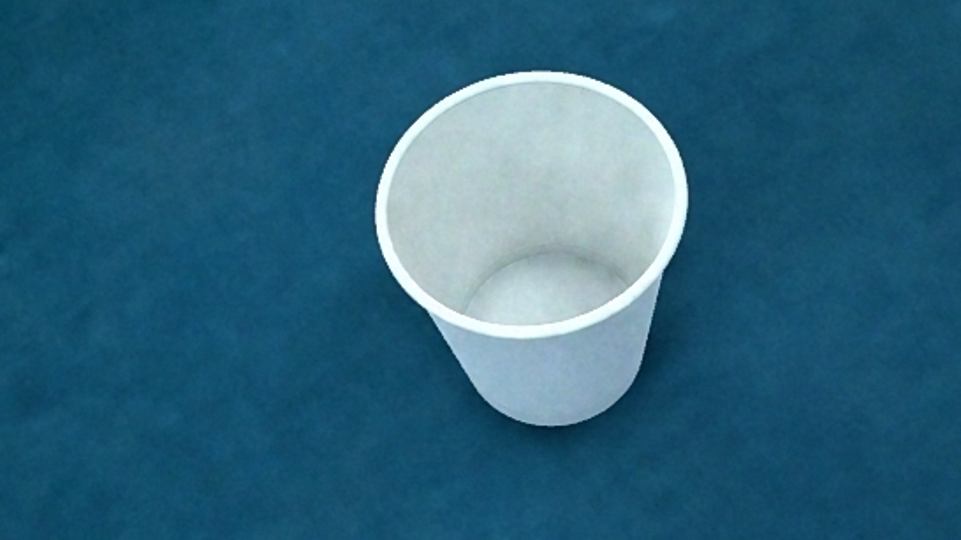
Prompt: What's the minimum gripper opening that fits around the white paper cup?
Response: 7.1 centimeters

Prompt: Camera distance of the white paper cup?
Response: 33.5 centimeters

